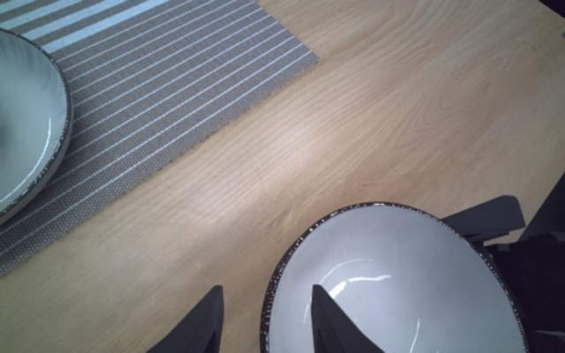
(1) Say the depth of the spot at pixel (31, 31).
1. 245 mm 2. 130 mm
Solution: 1
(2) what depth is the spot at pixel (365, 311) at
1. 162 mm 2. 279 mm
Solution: 1
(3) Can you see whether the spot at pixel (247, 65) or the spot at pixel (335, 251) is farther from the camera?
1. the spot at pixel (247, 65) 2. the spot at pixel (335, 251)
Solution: 1
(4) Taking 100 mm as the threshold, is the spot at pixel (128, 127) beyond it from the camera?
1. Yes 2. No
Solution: 1
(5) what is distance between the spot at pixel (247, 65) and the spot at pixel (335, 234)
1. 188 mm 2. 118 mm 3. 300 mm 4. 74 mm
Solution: 1
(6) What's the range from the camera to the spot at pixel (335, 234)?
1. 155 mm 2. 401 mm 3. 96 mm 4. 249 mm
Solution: 1
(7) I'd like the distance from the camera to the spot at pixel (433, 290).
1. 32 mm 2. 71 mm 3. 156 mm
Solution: 3
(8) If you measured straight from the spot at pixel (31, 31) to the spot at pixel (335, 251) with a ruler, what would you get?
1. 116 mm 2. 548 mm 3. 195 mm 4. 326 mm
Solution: 4
